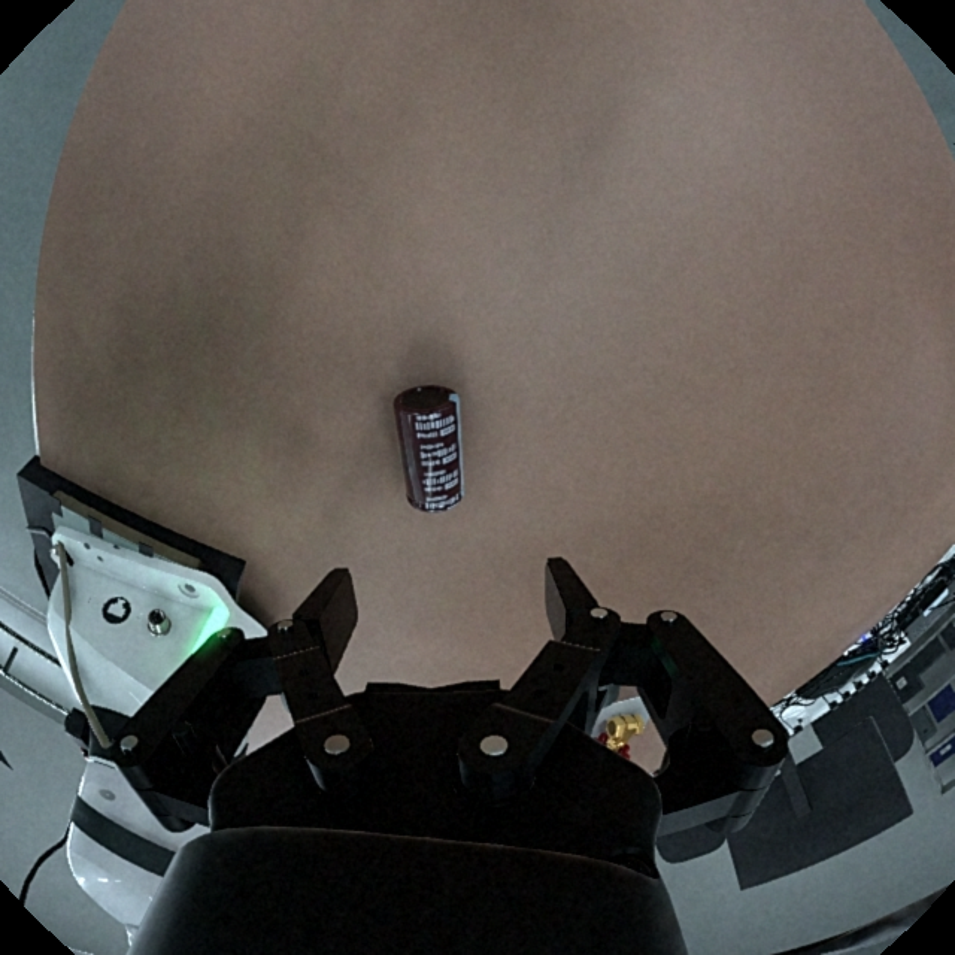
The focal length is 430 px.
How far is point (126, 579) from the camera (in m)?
0.232
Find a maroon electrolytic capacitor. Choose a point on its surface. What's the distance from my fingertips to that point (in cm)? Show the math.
Where the fingertips would meet: pixel (449, 581), depth ≈ 16.3 cm
Maroon electrolytic capacitor: pixel (427, 433), depth ≈ 19.9 cm
Ahead = object depth − fingertip depth = 19.9 − 16.3 = 3.6 cm
Right of the fingertips ≈ -1.3 cm
Down from the fingertips ≈ -6.1 cm
Distance = √(ahead² + right² + down²) = √(3.6² + (-1.3)² + (-6.1)²) = 7.2 cm
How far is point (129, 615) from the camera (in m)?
0.216
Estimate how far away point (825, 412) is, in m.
0.250
